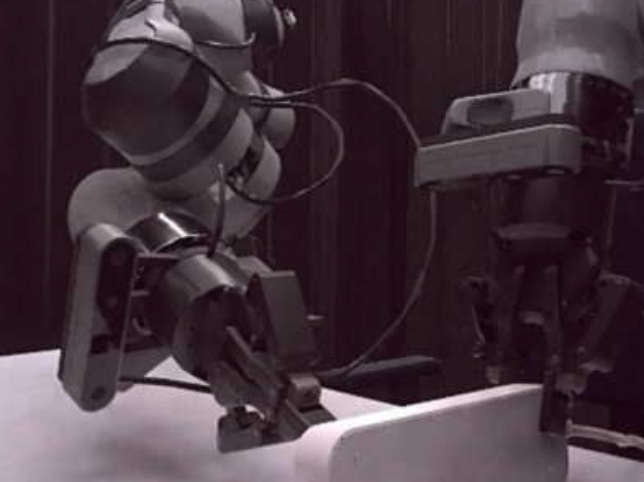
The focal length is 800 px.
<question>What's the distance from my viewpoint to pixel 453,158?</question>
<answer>51.6 centimetres</answer>
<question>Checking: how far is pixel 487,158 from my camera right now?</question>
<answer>49.4 centimetres</answer>
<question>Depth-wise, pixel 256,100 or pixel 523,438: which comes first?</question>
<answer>Pixel 523,438</answer>
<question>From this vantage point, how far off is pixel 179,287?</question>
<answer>52.5 centimetres</answer>
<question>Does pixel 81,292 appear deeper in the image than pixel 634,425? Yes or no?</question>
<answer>No</answer>
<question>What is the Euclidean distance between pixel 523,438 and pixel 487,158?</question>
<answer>17.4 centimetres</answer>
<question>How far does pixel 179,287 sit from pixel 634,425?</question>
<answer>96.2 centimetres</answer>
